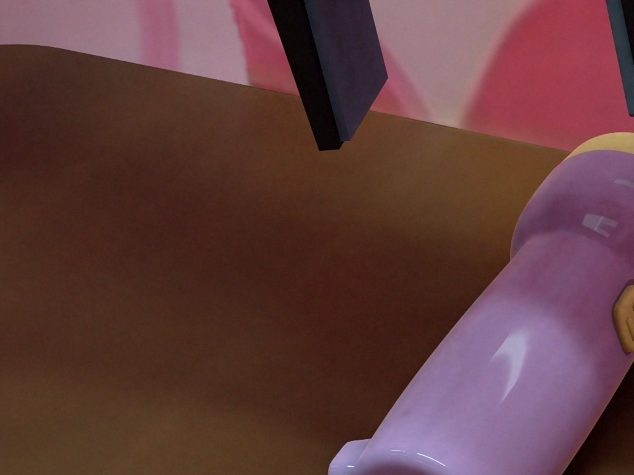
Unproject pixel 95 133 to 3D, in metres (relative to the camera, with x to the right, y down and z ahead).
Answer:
(-0.060, -0.028, 0.686)

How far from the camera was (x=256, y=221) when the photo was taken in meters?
0.640

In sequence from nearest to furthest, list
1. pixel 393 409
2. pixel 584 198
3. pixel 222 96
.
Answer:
pixel 393 409
pixel 584 198
pixel 222 96

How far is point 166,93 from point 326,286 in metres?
0.114

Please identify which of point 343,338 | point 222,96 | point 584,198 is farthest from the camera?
point 222,96

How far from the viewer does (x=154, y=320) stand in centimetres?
60.4

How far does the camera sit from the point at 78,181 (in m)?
0.664

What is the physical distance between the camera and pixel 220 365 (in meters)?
0.586

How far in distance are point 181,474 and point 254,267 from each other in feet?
0.278

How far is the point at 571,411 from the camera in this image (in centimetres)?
51.7

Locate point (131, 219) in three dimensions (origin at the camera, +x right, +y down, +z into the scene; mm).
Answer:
(-48, -5, 646)

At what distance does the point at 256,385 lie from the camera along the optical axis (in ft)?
1.895

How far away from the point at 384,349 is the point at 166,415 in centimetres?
5.4

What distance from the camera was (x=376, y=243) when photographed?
626 mm

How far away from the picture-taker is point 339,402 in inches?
22.41

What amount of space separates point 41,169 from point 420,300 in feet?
0.408

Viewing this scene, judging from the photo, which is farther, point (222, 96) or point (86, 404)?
point (222, 96)

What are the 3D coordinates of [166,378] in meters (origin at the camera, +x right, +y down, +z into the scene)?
(-0.035, 0.033, 0.583)

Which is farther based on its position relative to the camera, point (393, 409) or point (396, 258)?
point (396, 258)

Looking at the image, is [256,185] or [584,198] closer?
[584,198]

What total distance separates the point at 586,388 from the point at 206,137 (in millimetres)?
188

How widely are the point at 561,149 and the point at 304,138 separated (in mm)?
69

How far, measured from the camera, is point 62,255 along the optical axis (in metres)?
0.633
